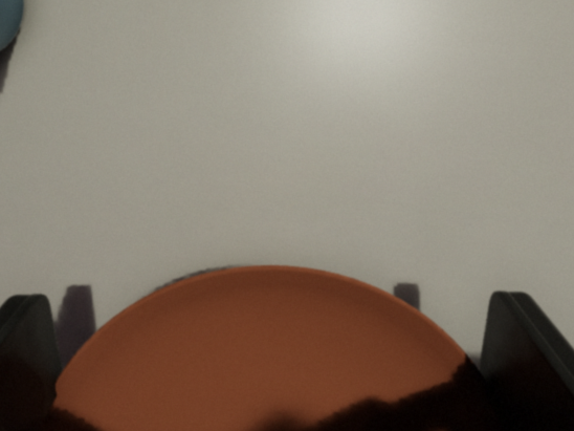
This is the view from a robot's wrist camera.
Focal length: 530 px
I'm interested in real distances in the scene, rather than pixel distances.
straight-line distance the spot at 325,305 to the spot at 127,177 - 6.9 cm
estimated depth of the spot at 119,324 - 10.1 cm
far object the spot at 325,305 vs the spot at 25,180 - the spot at 25,180
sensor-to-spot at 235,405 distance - 11.0 cm
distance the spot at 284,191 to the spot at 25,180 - 7.0 cm
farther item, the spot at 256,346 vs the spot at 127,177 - the spot at 127,177
